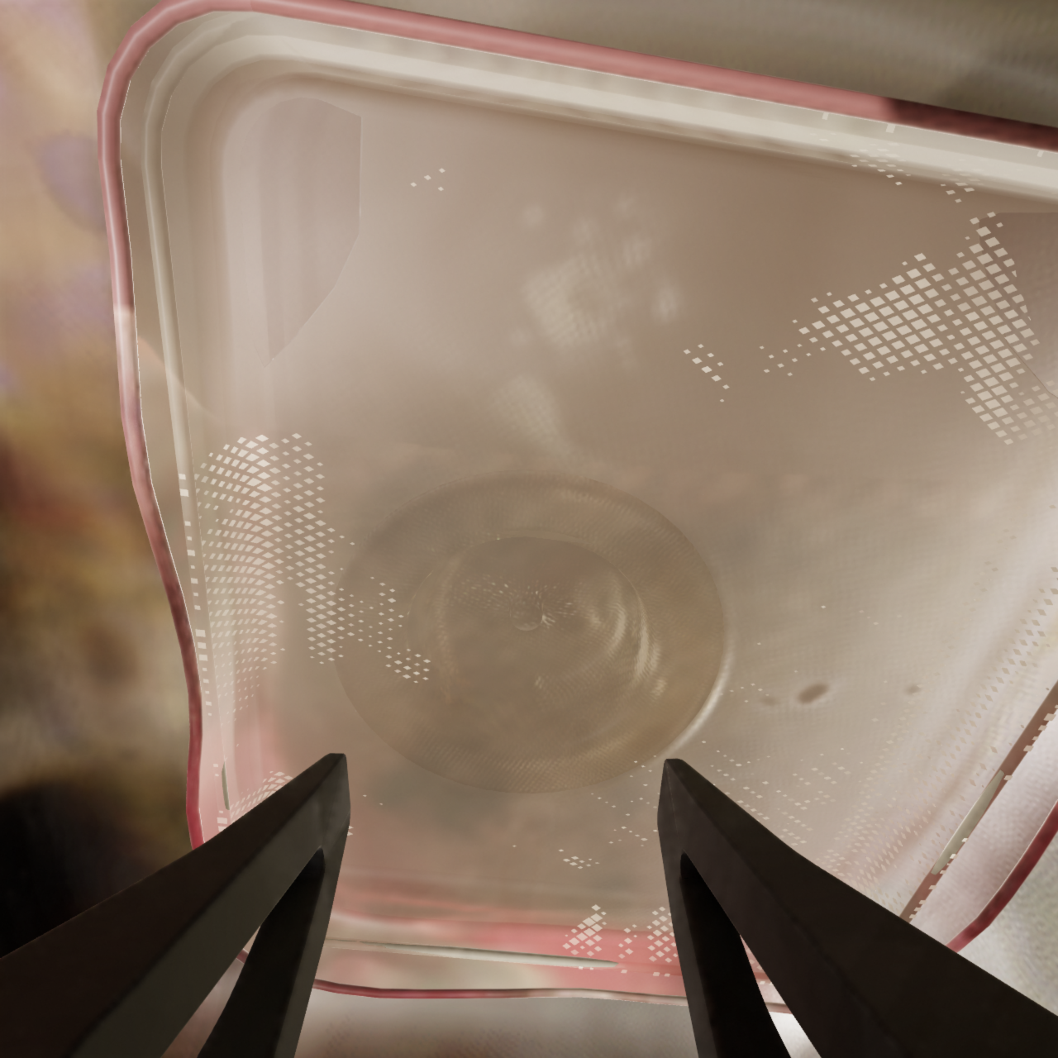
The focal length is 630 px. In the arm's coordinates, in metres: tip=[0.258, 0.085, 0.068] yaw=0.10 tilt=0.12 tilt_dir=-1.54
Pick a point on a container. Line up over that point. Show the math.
Container: pixel (526, 957)
Spot straight below the gripper: (513, 586)
Error right in the picture ≈ 0.008 m
Error up in the picture ≈ -0.148 m
Picture right, in the arm's axes = (cos(yaw), sin(yaw)) = (cos(0.10), sin(0.10)) = (0.995, 0.100)
Picture up, in the arm's axes = (-sin(yaw), cos(yaw)) = (-0.100, 0.995)
Move = error right × picture right + error up × picture up = 0.008 × (0.995, 0.100) + (-0.148) × (-0.100, 0.995) = (0.023, -0.146) m
Target = tip + move = (0.258, 0.085) + (0.023, -0.146) = (0.281, -0.061) m
Distance to move = √(0.023² + (-0.146)²) = 0.148 m
Lined up already (within 0.02 m)? 0.148 ≥ 0.02, so no
